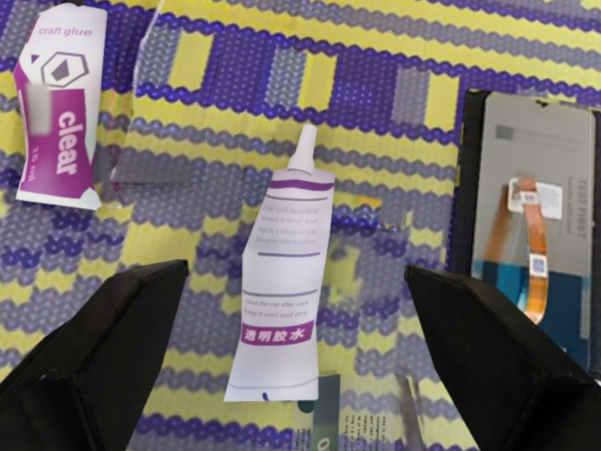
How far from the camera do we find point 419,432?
167mm

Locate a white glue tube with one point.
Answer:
[278,306]

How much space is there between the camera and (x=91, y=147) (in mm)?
167

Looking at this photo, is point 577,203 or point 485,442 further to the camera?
point 577,203

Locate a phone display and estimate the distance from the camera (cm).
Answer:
[598,154], 19.6 cm

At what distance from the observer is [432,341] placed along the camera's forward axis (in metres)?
0.086

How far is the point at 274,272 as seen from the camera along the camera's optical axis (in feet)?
0.525

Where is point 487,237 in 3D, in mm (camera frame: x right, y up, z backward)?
(108, -7, -179)

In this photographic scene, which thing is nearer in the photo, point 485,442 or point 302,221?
point 485,442

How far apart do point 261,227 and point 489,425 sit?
122 millimetres

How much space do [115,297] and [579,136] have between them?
10.13 inches

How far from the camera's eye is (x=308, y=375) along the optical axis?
0.160m

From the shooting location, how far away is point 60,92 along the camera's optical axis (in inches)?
6.49

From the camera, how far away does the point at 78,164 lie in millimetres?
161

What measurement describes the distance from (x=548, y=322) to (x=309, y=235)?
14.4 centimetres

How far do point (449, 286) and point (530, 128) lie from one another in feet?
0.557

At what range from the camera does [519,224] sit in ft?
0.595

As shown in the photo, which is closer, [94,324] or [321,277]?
[94,324]

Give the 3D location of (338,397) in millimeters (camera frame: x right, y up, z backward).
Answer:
(20, -90, -164)
